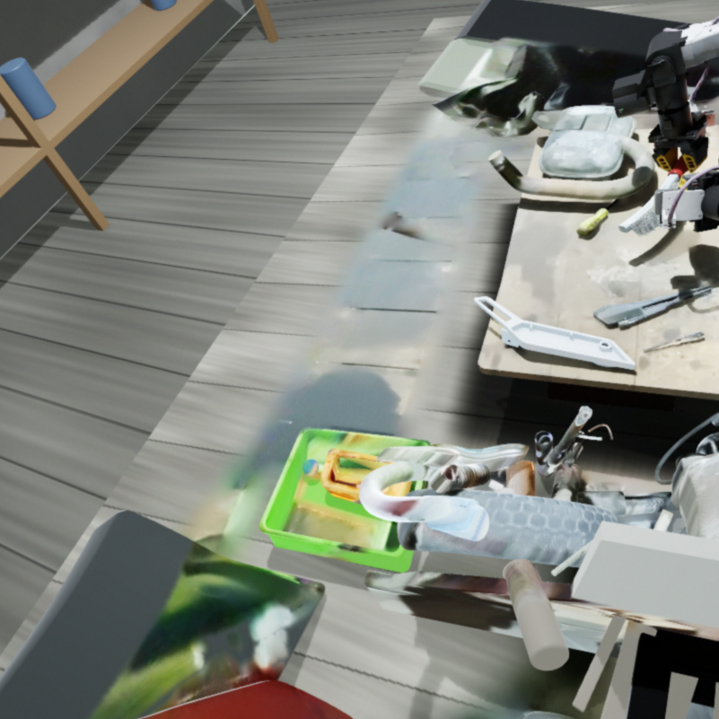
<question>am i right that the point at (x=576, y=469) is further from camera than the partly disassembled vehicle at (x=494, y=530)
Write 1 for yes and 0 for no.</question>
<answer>1</answer>
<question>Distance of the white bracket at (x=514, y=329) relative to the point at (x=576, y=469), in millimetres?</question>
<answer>314</answer>
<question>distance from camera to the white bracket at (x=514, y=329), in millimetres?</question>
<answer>1204</answer>
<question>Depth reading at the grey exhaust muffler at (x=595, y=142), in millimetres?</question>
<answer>1401</answer>
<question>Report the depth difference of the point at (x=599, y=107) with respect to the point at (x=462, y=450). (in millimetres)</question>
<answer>355</answer>
